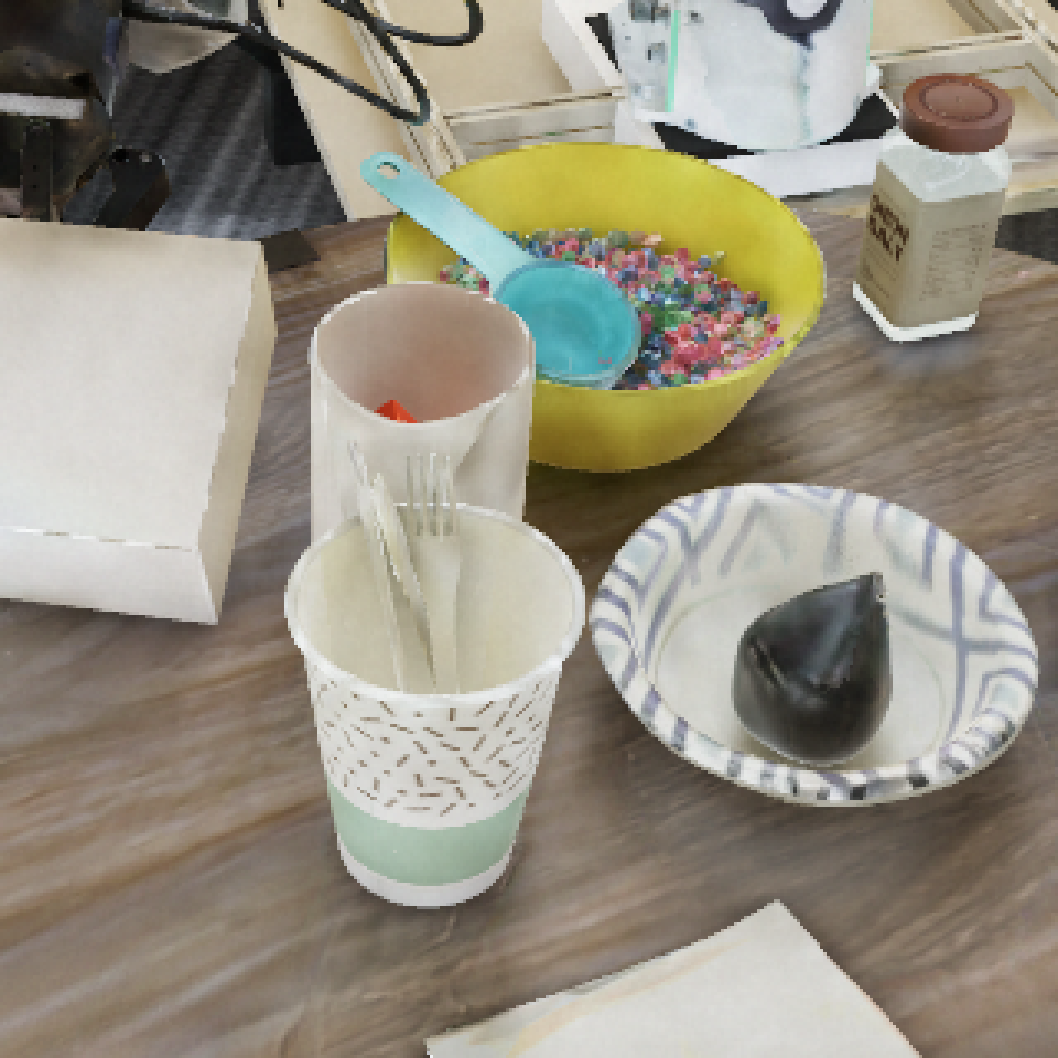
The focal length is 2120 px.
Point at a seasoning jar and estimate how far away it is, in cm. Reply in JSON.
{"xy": [920, 266], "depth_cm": 88.5}
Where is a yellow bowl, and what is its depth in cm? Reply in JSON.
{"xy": [596, 180], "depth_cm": 91.6}
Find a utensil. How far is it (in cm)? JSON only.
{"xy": [567, 342], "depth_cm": 87.2}
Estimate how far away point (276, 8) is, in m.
1.734
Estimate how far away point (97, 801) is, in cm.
72.3
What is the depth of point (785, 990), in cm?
64.8
